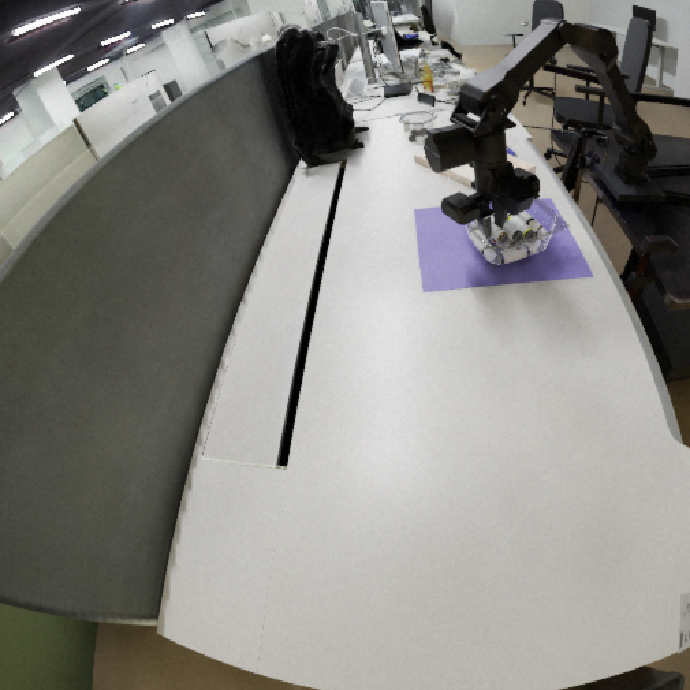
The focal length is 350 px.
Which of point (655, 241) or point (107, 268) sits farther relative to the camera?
point (655, 241)

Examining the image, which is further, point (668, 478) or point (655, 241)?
point (655, 241)

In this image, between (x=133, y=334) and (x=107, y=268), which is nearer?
(x=107, y=268)

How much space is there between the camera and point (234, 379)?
1.977 ft

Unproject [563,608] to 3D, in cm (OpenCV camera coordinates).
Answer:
(25.3, 31.7, 27.8)

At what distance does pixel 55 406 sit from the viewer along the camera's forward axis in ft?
0.983

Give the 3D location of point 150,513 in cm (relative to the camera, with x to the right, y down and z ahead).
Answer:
(-28.0, 25.0, 42.2)

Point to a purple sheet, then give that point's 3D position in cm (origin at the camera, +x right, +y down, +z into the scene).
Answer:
[562, 253], at (41.6, -16.8, 56.9)

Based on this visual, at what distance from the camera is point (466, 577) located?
0.341m

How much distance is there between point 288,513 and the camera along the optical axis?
444mm

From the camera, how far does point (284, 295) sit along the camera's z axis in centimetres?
69.2

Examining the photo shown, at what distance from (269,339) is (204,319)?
12.6 centimetres

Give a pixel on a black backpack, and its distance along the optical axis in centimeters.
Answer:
(319, 93), 85.3 centimeters

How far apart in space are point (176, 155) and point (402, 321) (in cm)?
49.2

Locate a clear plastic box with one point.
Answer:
(558, 224)

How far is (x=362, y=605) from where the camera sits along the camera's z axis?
0.350 m

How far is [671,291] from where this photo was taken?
43.3 centimetres

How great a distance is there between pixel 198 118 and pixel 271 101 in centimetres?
42.8

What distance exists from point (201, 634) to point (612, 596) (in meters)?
0.536

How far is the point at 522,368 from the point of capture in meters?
0.474
